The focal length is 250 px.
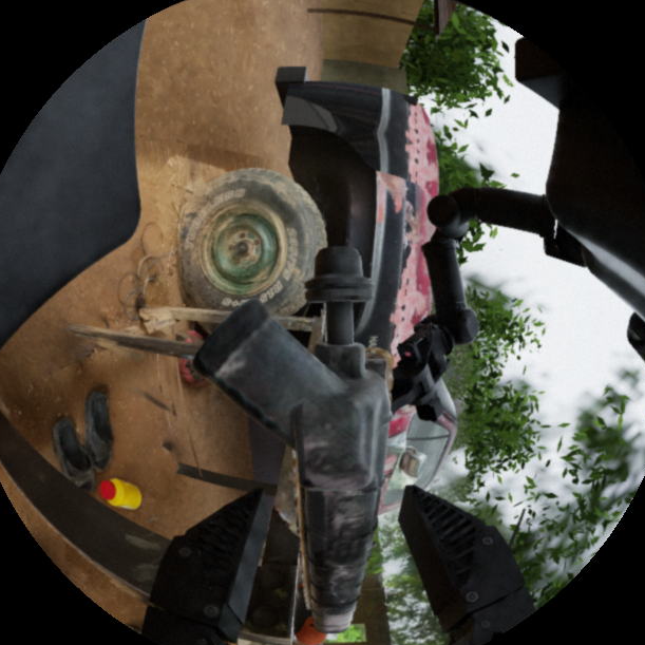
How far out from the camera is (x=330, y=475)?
0.215ft

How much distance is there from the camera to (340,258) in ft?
0.292

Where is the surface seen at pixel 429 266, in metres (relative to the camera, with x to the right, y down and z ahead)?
(0.236, -0.125, 0.500)

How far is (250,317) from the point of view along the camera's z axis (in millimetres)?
69

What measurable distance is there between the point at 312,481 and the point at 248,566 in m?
0.052

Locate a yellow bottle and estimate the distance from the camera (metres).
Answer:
[128,495], 0.484 metres

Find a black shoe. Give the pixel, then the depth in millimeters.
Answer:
[97,401], 516 millimeters

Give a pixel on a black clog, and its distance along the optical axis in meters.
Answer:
(70, 439), 0.369 meters

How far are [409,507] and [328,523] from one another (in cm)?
4.0

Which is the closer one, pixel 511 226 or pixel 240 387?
pixel 240 387

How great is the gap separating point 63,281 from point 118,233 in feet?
0.472

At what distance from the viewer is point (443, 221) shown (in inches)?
17.41

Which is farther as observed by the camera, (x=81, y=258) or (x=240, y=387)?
(x=81, y=258)

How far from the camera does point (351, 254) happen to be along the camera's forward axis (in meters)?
0.090

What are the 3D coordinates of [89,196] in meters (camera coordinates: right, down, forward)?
(-0.363, -0.200, 0.221)

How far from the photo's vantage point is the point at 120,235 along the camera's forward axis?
1.052ft

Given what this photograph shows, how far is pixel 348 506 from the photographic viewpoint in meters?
0.080

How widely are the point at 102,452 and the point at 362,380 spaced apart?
87.1 centimetres

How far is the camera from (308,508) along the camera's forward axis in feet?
0.282

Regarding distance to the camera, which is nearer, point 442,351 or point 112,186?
point 112,186
